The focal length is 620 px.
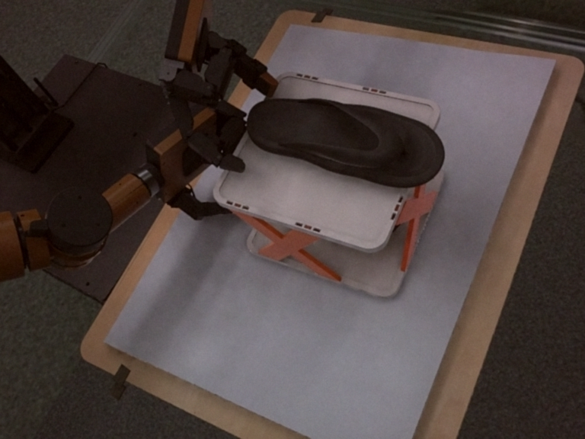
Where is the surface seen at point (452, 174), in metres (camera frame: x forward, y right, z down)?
(1.002, 0.256, -0.073)

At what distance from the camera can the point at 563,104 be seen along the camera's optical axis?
1038mm

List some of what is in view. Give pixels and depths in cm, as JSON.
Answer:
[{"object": "black flip flop", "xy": [414, 146], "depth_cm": 81.8}]

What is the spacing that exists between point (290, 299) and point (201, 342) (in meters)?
0.15

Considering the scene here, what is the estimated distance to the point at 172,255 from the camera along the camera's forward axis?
1.05 metres

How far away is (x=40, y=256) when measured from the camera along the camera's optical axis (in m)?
0.77

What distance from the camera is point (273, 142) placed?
86.4 centimetres

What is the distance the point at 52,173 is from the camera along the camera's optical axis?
5.049 ft

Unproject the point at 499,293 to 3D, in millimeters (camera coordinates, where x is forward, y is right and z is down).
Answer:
(910, 301, 108)

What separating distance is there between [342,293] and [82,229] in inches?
15.50

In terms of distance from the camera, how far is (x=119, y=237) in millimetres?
1395

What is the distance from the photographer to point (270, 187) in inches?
33.96

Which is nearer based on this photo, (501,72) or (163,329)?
(163,329)

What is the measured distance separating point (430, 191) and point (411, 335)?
22.4 cm

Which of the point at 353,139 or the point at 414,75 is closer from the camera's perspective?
the point at 353,139

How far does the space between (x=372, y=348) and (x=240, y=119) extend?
39.7 centimetres

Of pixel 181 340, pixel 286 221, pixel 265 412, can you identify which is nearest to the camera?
pixel 286 221

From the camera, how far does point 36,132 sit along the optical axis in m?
1.55
